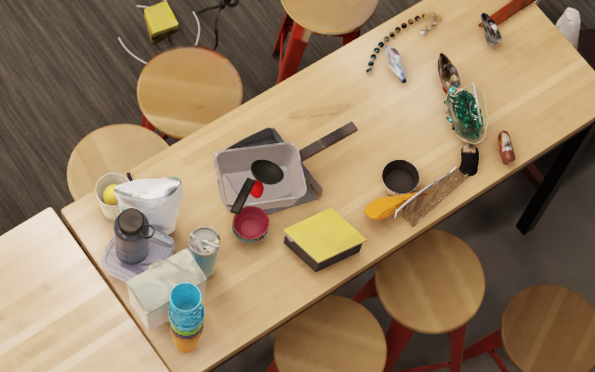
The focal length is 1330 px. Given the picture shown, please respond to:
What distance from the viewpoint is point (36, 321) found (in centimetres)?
350.9

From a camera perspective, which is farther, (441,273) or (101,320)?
(441,273)

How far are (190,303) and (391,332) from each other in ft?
3.191

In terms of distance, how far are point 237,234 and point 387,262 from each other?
59.5cm

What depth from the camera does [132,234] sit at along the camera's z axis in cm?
336.2

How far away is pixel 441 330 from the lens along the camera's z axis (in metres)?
3.927

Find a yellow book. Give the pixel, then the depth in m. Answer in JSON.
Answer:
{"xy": [321, 234], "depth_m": 3.589}

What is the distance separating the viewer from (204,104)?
415.2 centimetres

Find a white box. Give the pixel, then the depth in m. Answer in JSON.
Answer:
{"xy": [156, 314], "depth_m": 3.376}

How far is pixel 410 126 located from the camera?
386.1 centimetres

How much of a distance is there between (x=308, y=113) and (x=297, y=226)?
40.6cm

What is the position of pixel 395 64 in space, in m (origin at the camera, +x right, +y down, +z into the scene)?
(0.287, -0.354, 3.886)

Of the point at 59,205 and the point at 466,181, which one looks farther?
the point at 59,205

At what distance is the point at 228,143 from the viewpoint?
3.783 metres

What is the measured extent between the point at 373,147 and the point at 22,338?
1.118 metres

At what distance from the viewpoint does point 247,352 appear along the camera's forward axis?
456.7 centimetres

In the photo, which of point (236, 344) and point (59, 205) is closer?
point (236, 344)

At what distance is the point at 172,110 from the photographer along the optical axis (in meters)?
4.134

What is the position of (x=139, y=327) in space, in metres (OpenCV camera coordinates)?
(-0.419, 0.377, 3.536)
